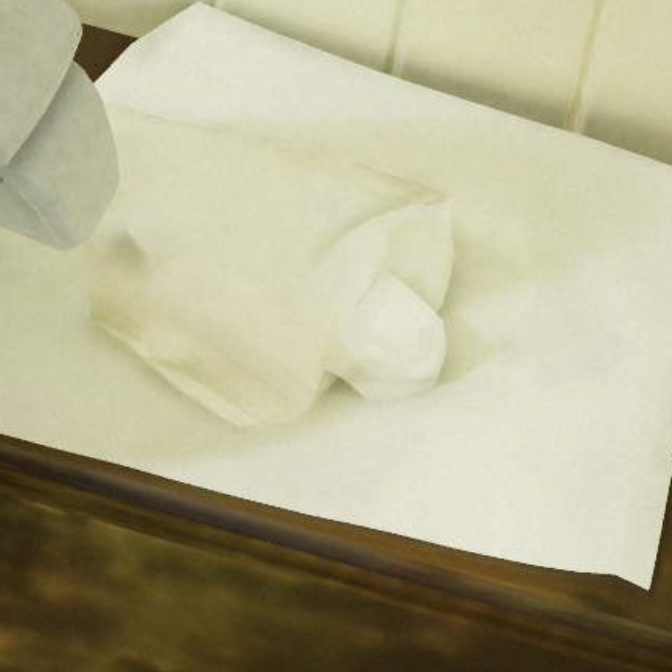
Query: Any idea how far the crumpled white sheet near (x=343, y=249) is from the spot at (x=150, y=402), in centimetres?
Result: roughly 10.0 centimetres
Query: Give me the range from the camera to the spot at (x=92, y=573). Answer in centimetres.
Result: Close to 106.6 centimetres.
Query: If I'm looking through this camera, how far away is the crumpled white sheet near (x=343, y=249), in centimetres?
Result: Looks like 114.2 centimetres.
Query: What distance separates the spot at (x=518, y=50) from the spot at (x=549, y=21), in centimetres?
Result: My estimate is 2.1 centimetres.
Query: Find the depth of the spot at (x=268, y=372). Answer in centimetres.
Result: About 112.8 centimetres.
